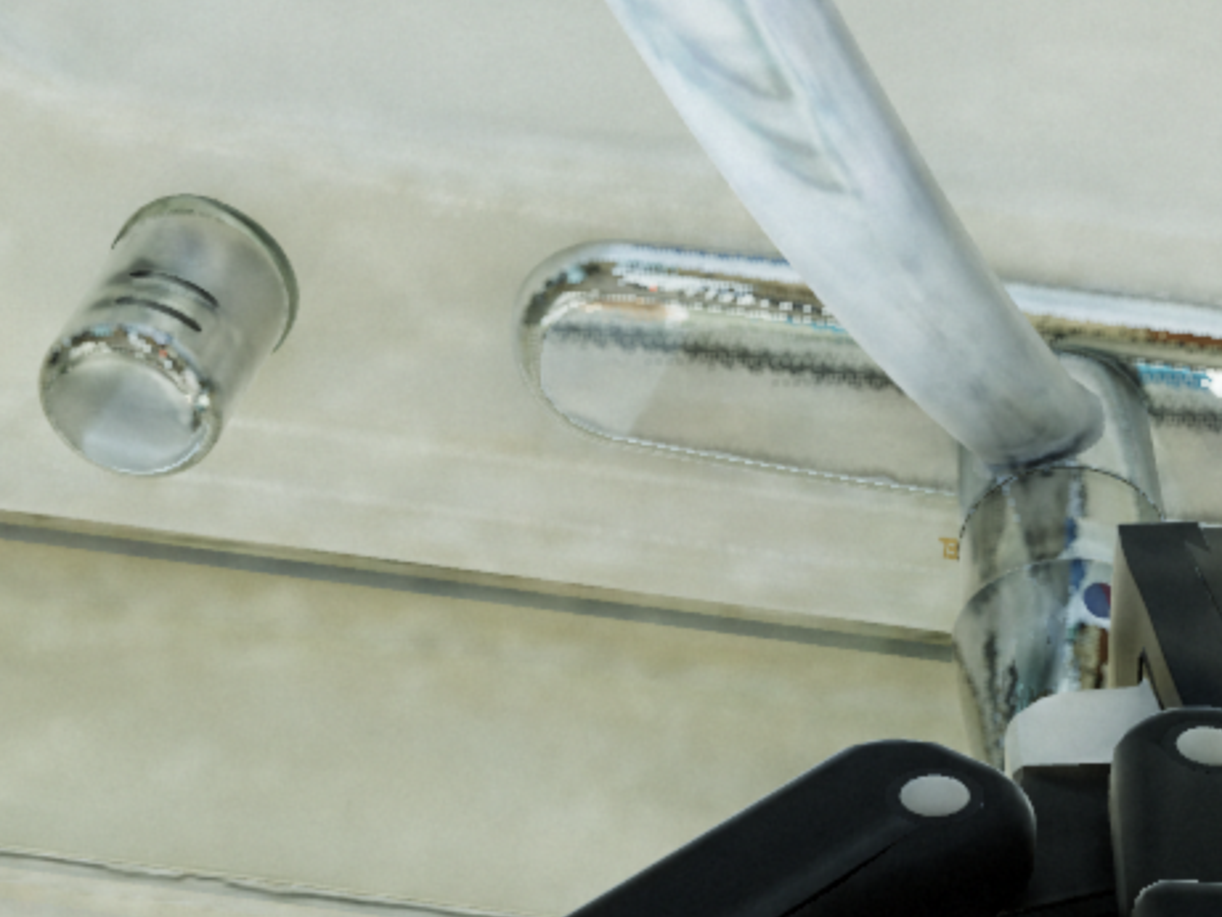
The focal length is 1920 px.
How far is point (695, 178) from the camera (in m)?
0.440
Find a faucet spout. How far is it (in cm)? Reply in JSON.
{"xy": [865, 213], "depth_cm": 29.4}
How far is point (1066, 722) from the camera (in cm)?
13.6
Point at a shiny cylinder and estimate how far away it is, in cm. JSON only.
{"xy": [181, 311], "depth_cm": 41.4}
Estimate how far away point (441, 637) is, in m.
0.525
